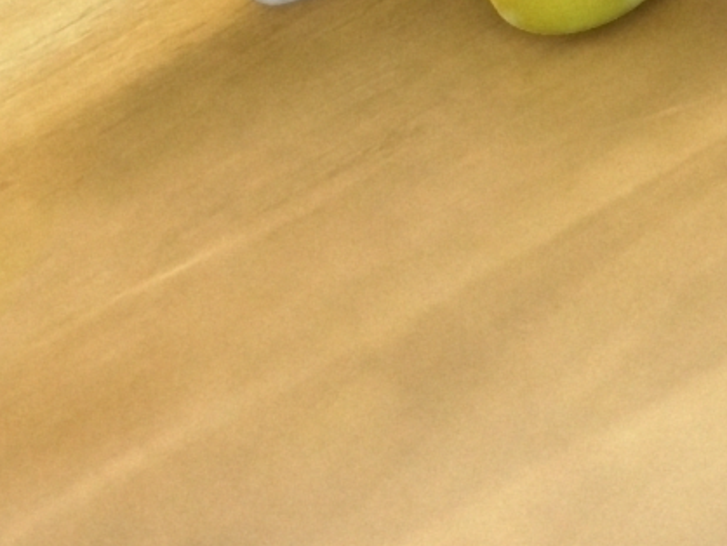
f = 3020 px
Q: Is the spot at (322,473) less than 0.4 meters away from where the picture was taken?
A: No
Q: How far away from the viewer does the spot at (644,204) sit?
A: About 0.821 meters
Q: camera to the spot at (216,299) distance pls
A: About 0.858 meters
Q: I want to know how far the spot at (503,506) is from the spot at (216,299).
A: About 0.136 meters
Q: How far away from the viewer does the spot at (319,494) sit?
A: About 0.784 meters
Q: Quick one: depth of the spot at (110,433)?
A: About 0.832 meters
